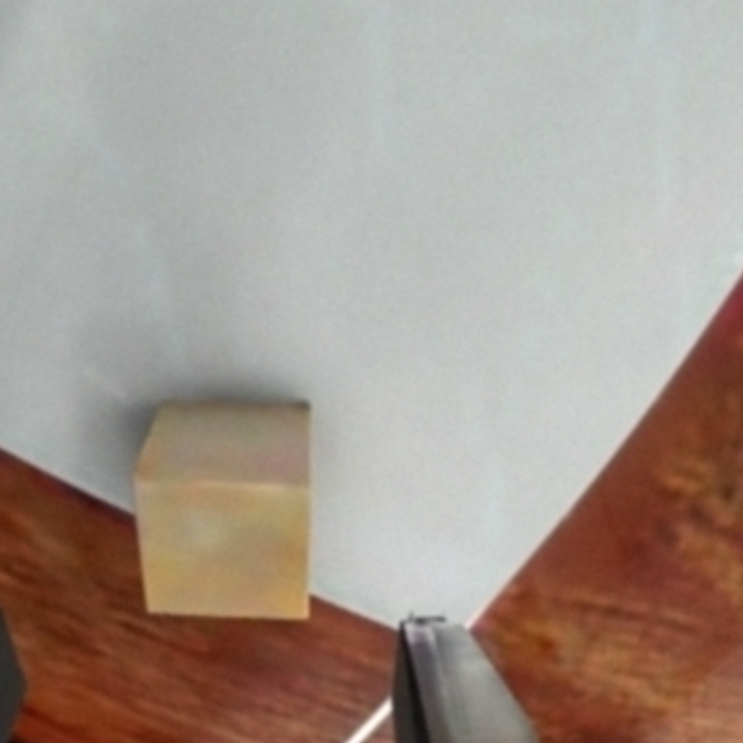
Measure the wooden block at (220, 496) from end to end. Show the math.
True size ≈ 4.1 cm
Edge pixels: (218, 616), (223, 402)
Size in pixels = sqrt((223 - 218)^2 + (616 - 402)^2) = 214 px
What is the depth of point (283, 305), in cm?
13.8
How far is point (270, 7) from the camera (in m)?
0.12
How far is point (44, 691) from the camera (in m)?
0.18
